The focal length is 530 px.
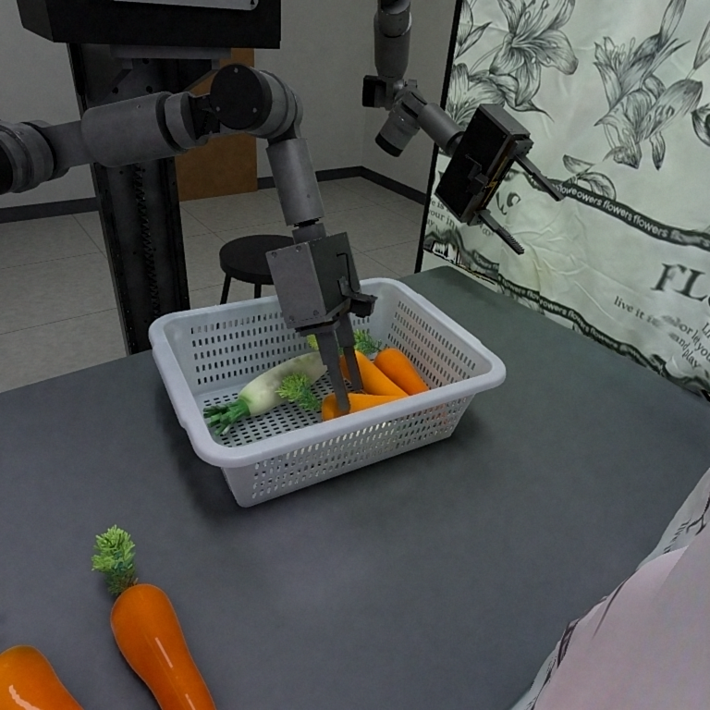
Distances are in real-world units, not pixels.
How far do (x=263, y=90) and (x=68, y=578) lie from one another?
44.9 cm

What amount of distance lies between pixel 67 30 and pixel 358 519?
616mm

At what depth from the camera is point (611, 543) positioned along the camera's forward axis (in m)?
0.527

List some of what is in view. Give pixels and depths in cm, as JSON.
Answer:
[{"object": "orange carrot", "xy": [158, 630], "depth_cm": 38.3}, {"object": "white plastic basket", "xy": [238, 476], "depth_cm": 48.5}]

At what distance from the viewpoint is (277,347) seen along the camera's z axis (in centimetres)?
68.8

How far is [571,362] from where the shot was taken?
0.795 meters

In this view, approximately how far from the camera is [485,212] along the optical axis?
85.0 cm

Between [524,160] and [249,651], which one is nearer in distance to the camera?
[249,651]

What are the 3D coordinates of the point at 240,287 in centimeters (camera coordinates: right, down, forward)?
(-53.4, -31.8, 248.6)

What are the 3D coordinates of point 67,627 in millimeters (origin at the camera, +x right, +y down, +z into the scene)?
(-226, 215, 419)

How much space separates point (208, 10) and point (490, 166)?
0.431 metres

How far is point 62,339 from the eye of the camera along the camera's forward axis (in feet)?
6.632

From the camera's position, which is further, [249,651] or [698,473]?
[698,473]

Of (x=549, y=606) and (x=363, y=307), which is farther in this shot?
(x=363, y=307)

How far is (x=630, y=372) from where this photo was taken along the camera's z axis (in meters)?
0.786

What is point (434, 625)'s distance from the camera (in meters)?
0.443

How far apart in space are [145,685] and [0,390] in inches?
67.23

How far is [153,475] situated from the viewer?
0.552m
